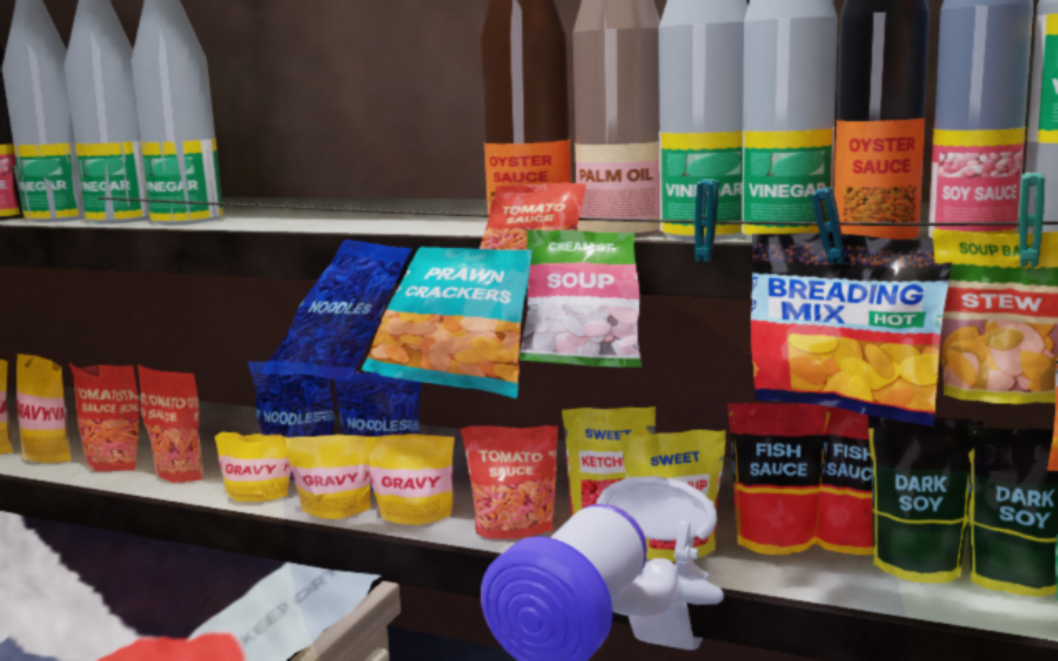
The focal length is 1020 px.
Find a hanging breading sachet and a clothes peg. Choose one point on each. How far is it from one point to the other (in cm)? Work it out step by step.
Hanging breading sachet: pixel (799, 307), depth ≈ 75.2 cm
Clothes peg: pixel (1039, 205), depth ≈ 65.9 cm
Difference in the image plane ≈ 14.5 cm
Depth difference = 75.2 - 65.9 = 9.3 cm
Total distance = √(difference in the image plane² + depth difference²) = √(14.5² + 9.3²) = 17.2 cm
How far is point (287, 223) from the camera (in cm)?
104.4
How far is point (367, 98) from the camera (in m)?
1.24
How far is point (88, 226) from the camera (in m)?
1.09
